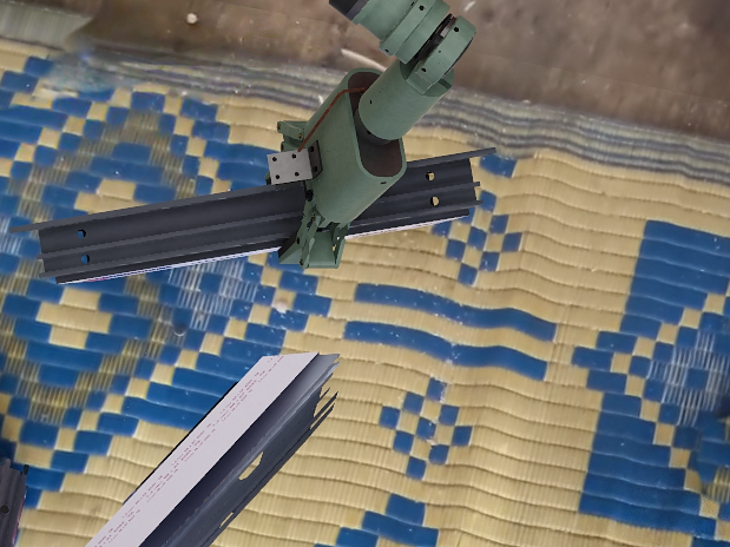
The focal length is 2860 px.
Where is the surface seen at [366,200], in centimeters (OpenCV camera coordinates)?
(0.1, -5.9, 232.1)

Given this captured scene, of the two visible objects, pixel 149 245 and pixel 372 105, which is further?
pixel 149 245

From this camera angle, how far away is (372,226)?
2450 mm

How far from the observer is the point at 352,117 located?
229.4 centimetres

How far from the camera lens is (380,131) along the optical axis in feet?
7.427

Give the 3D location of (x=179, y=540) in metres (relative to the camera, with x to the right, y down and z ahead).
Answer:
(-0.155, 0.224, 2.397)

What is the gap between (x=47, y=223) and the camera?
2417 mm

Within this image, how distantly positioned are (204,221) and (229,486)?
0.227m

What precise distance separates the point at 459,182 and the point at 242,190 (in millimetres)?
186

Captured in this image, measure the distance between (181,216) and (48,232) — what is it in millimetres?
113

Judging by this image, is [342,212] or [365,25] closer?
[365,25]

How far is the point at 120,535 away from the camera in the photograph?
2349mm

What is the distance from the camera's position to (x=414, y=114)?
223.5cm

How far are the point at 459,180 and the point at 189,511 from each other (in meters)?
0.366

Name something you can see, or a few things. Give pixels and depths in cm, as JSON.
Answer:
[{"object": "aluminium profile", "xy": [126, 246], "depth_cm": 243.8}]

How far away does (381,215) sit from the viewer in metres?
2.443

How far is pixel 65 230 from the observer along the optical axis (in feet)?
8.000
